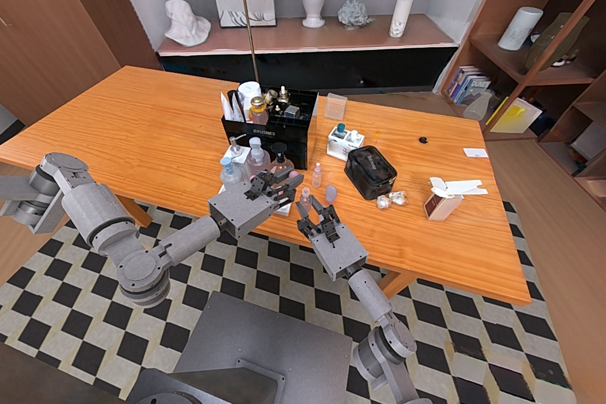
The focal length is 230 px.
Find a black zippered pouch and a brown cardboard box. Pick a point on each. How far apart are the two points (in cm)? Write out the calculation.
Black zippered pouch: pixel (364, 170), depth ~ 78.2 cm
Brown cardboard box: pixel (452, 193), depth ~ 64.7 cm
Gap in the image plane ~ 22.1 cm
Depth gap = 78.2 - 64.7 = 13.5 cm
Straight-line distance = sqrt(gap in the image plane**2 + depth gap**2) = sqrt(22.1**2 + 13.5**2) = 25.9 cm
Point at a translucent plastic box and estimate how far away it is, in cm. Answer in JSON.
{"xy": [332, 108], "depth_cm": 105.8}
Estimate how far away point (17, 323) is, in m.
1.237
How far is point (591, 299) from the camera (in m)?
1.294
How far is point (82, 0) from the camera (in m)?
1.276
